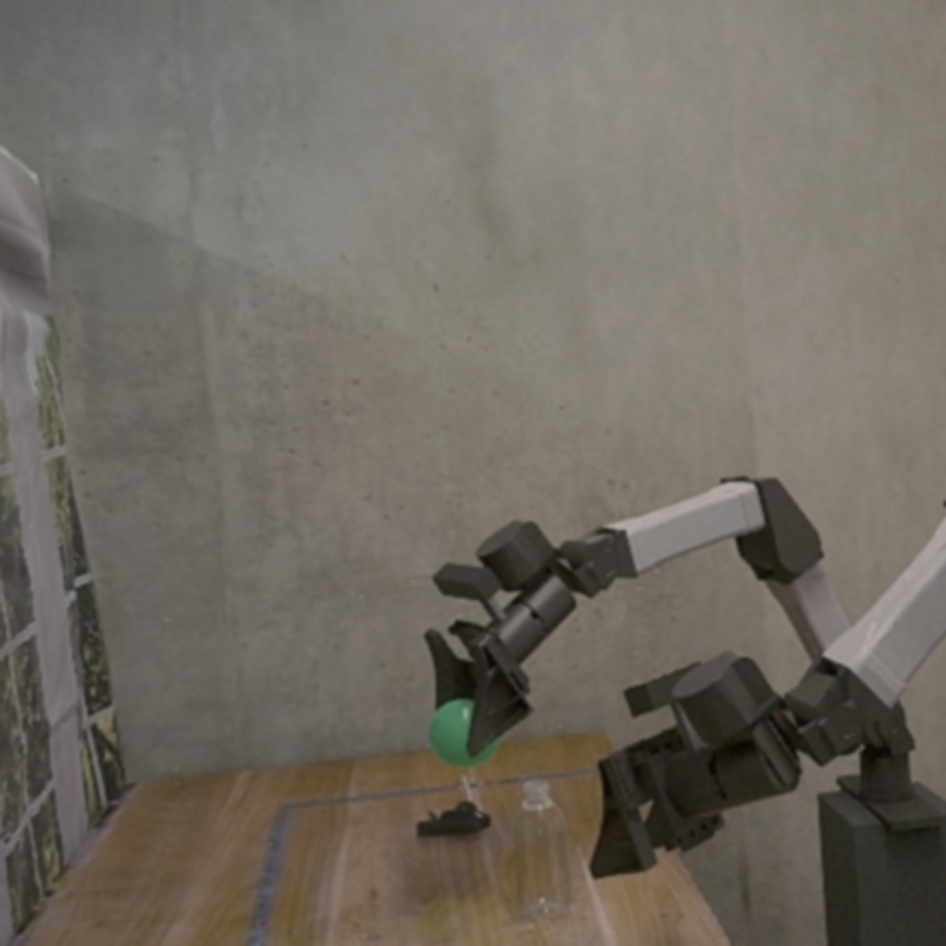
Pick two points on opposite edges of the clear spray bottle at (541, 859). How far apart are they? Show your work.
Actual size ≈ 14.2 cm
Opposite edges: (541, 779), (541, 917)
Size in the image = 917 − 779 = 138 px
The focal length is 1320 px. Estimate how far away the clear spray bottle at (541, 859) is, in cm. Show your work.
Depth = focal length × actual size / size in the image = 1320 × 14.2 / 138 = 135.8 cm
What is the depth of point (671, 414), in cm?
214.6
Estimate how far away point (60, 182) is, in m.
2.013
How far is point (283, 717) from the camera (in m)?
2.079
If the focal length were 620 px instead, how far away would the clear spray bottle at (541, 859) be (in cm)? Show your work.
Depth = focal length × actual size / size in the image = 620 × 14.2 / 138 = 63.8 cm
